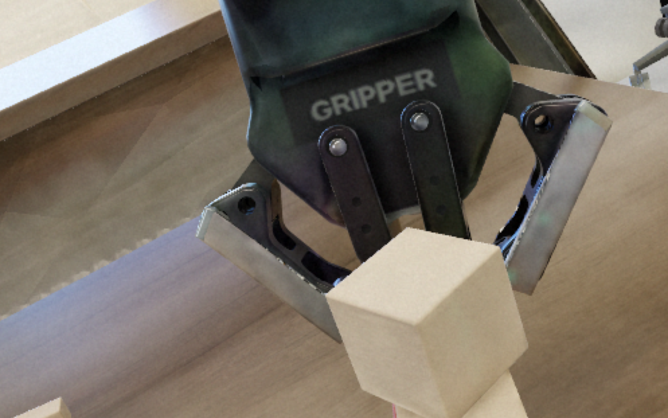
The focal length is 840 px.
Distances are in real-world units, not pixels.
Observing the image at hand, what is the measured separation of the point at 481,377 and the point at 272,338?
8.96 inches

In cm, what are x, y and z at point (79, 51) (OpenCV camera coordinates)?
(-16.0, -9.9, 52.3)

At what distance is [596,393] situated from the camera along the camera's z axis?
310mm

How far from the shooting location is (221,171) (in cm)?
58.1

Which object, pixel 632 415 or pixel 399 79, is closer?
pixel 399 79

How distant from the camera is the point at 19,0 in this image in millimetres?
598

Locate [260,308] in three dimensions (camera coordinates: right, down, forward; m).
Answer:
(-0.038, 0.052, 0.438)

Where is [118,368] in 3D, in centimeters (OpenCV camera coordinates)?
(-11.1, 8.2, 43.1)

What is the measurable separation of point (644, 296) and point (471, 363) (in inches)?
7.28

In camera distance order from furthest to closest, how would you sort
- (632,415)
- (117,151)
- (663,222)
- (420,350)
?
(117,151)
(663,222)
(632,415)
(420,350)

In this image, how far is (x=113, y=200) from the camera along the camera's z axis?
1.845 feet

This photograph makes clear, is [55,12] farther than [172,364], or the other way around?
[55,12]

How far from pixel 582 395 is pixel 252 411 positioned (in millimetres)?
138

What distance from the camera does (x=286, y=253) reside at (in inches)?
10.58

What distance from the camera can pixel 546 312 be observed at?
35.9 centimetres

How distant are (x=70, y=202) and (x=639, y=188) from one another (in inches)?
13.93

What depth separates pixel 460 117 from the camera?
25.1 cm

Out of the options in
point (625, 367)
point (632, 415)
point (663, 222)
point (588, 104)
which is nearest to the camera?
point (588, 104)

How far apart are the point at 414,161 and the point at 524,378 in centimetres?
12.3

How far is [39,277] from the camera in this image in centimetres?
54.0

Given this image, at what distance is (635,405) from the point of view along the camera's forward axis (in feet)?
0.983

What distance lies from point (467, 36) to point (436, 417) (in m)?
0.112

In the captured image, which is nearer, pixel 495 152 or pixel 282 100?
pixel 282 100
